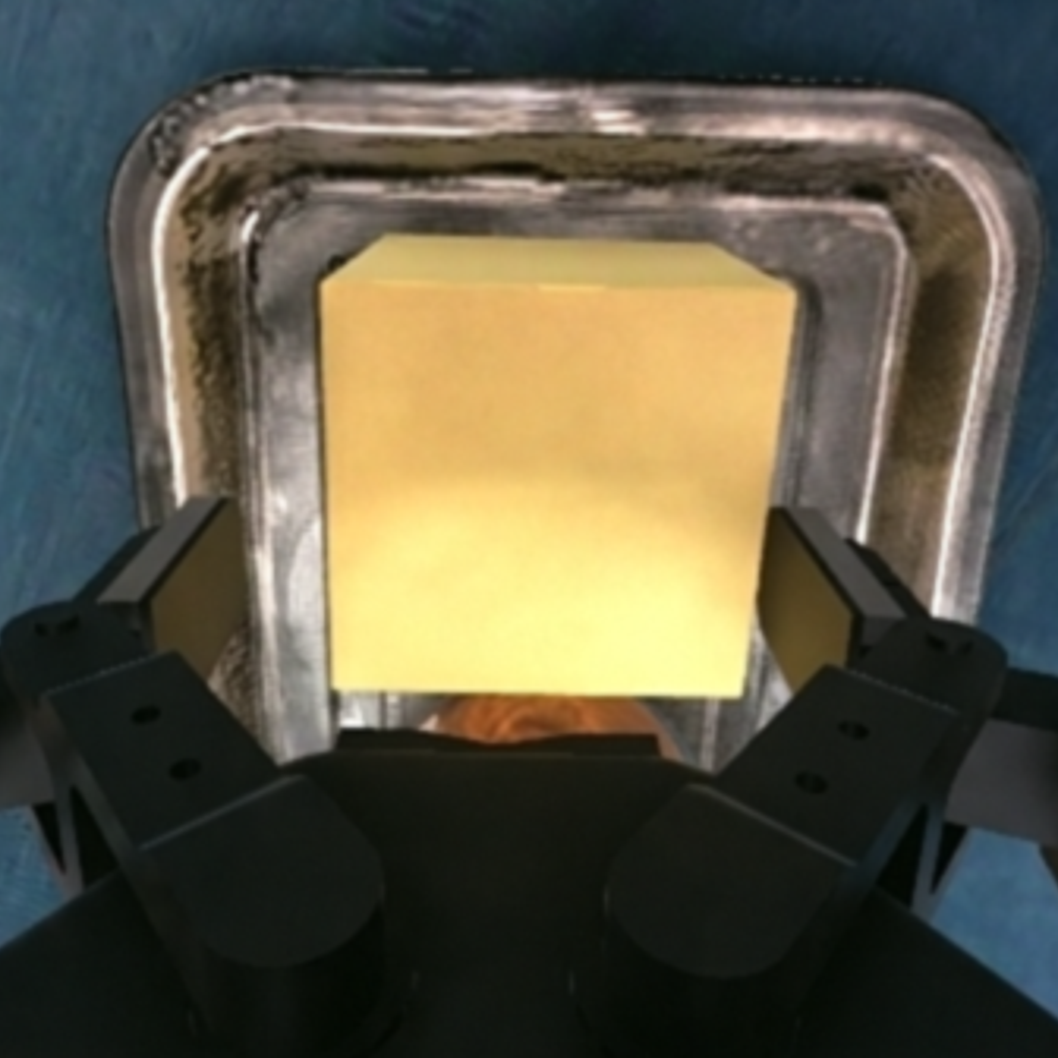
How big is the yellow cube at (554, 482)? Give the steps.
Physical size: about 8.2 cm
Opposite edges: (551, 692), (559, 239)
Size in pixels = sqrt((559 - 551)^2 + (692 - 239)^2) = 453 px
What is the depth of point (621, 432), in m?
0.137
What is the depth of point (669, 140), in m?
0.174
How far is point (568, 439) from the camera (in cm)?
13.8
